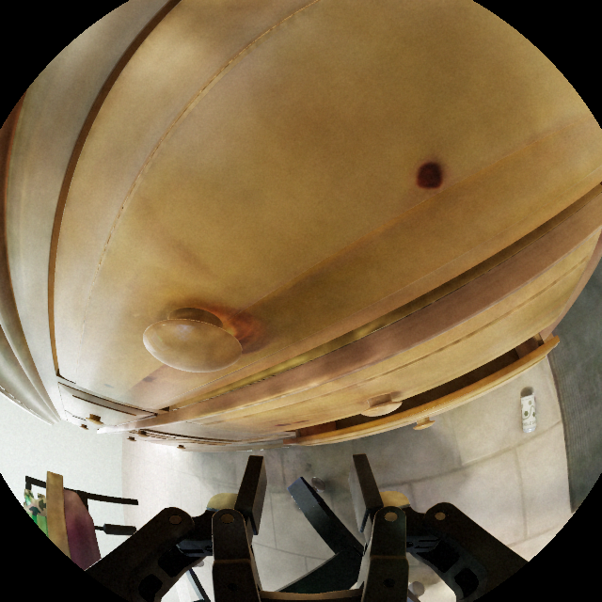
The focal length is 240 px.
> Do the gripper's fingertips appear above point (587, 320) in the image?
no
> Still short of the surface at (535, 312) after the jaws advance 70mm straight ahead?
no
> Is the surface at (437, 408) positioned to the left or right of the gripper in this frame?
right
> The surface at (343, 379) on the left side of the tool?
no
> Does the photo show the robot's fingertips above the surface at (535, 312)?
no
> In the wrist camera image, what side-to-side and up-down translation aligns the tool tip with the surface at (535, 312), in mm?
199mm to the right, then 75mm up
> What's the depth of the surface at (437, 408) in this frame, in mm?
303mm
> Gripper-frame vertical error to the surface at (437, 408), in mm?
93mm down
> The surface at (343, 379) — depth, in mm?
182mm
